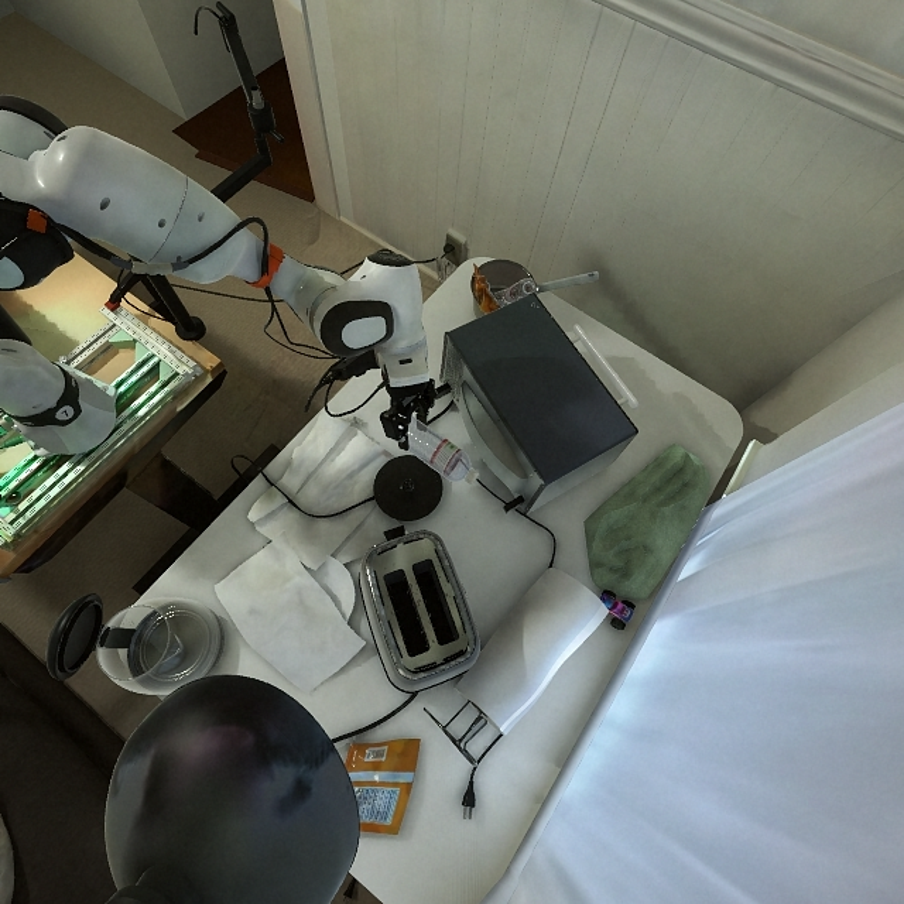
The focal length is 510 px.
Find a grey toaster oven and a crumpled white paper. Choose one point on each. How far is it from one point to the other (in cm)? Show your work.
Grey toaster oven: at (500, 358), depth: about 97.0 cm
Crumpled white paper: at (341, 459), depth: about 106.3 cm
Difference across the image: about 37.8 cm
Depth difference = 106.3 - 97.0 = 9.3 cm
Straight-line distance = sqrt(difference across the image^2 + depth difference^2) = sqrt(37.8^2 + 9.3^2) = 38.9 cm
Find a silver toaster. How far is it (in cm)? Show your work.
Location: (400, 613)
Opposite edges: (391, 530), (442, 683)
Apparent span = sqrt((442 - 391)^2 + (683 - 530)^2) = 161 px
Physical span: about 26.3 cm
Depth = focal length * physical span / apparent span = 510 * 26.3 / 161 = 83.3 cm
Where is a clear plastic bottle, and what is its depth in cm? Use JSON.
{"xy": [449, 459], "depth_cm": 93.0}
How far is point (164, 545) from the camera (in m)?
1.716
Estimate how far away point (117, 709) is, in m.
1.526
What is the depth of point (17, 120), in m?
0.531
